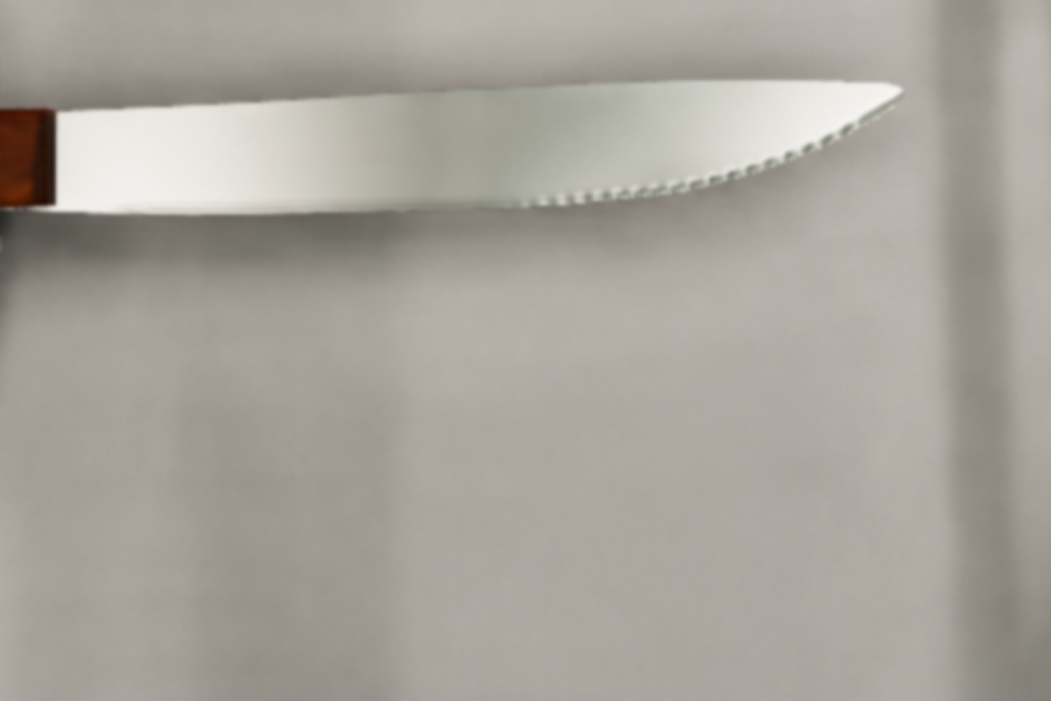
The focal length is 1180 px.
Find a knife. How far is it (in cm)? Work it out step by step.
Pixel: (454, 135)
Opposite edges: (294, 100), (298, 213)
Apparent size = √((298 − 294)² + (213 − 100)²) = 113 px
Actual size ≈ 1.5 cm
Depth = focal length × actual size / apparent size = 1180 × 1.5 / 113 = 15.7 cm
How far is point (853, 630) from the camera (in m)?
0.160
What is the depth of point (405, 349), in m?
0.170
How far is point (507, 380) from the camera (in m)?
0.168
